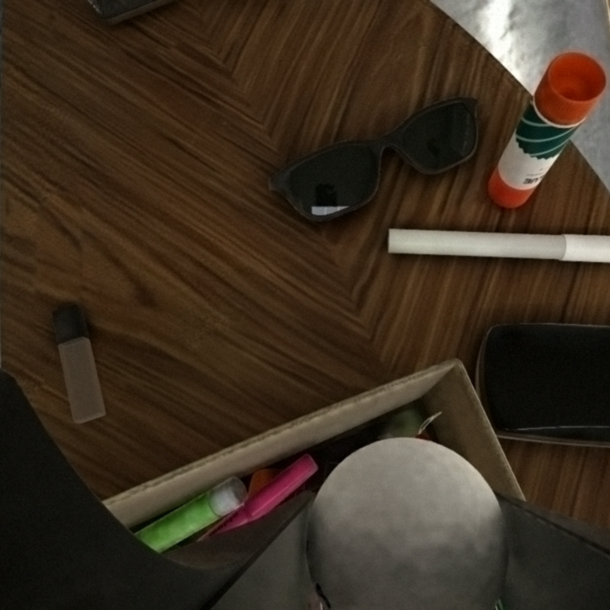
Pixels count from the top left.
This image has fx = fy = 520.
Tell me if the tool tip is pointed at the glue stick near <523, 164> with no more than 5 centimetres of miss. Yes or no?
no
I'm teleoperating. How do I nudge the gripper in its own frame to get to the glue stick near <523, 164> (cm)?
right by 7.6 centimetres; up by 3.4 centimetres; forward by 18.9 centimetres
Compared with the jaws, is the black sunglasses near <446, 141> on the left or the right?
right
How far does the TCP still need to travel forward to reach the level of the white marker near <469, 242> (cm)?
19.3 centimetres
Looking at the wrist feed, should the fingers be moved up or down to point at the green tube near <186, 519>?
down
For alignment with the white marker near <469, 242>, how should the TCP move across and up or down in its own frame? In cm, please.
right by 5.3 centimetres; down by 1.2 centimetres
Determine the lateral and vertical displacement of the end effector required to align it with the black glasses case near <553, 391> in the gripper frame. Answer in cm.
right by 8.8 centimetres; down by 6.2 centimetres
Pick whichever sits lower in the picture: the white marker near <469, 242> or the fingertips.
the fingertips
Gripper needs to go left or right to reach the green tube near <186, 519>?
left
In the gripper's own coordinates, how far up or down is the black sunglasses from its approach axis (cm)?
up by 3.6 centimetres
